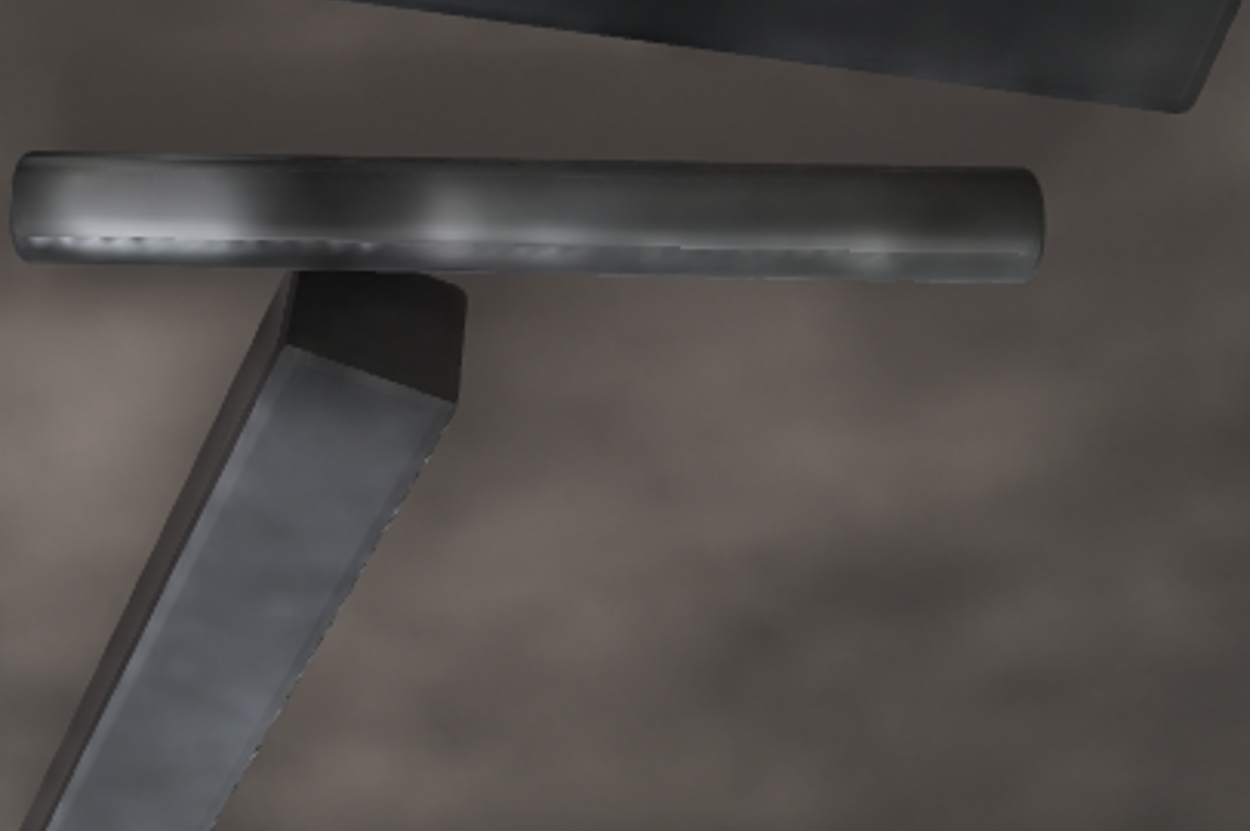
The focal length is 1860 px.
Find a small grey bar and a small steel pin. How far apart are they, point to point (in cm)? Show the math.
Small grey bar: at (244, 561), depth ≈ 11.0 cm
Small steel pin: at (204, 204), depth ≈ 9.9 cm
Offset in the image plane ≈ 2.1 cm
Depth offset = 11.0 - 9.9 = 1.1 cm
Distance = sqrt(offset in the image plane^2 + depth offset^2) = sqrt(2.1^2 + 1.1^2) = 2.4 cm
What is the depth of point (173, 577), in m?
0.111
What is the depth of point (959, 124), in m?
0.104
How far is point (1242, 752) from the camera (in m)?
0.138
